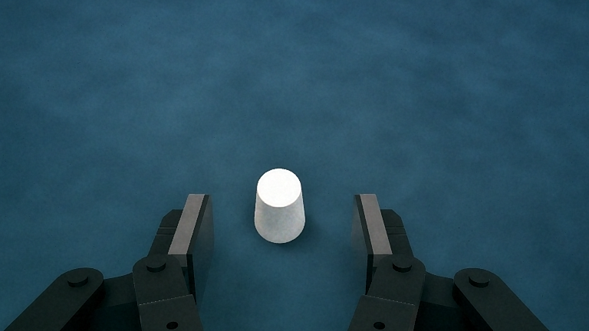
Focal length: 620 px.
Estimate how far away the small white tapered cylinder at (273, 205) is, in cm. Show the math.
Real size ≈ 1.7 cm
Edges: (255, 205), (303, 205)
Apparent size = 303 - 255 = 48 px
Distance = focal length × real size / apparent size = 620 × 1.7 / 48 = 22.0 cm
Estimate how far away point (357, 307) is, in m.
0.14
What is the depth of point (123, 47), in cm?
28.2
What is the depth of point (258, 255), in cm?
23.2
